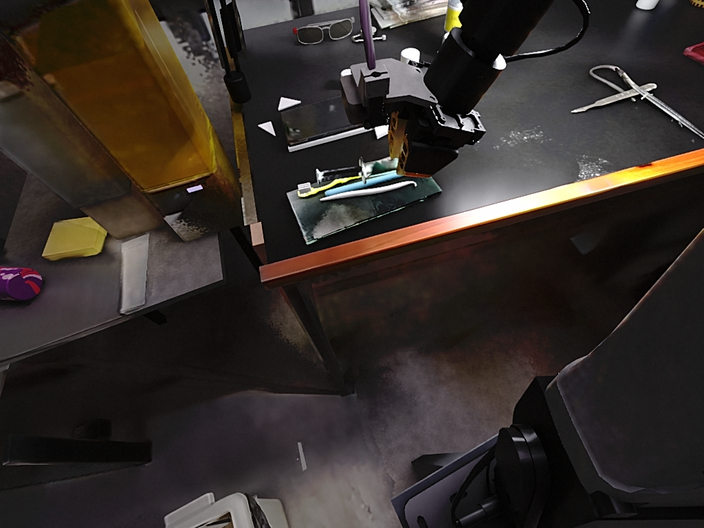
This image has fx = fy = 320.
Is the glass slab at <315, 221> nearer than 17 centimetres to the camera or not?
no
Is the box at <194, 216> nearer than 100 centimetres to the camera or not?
yes
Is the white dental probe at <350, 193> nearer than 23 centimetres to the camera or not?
no
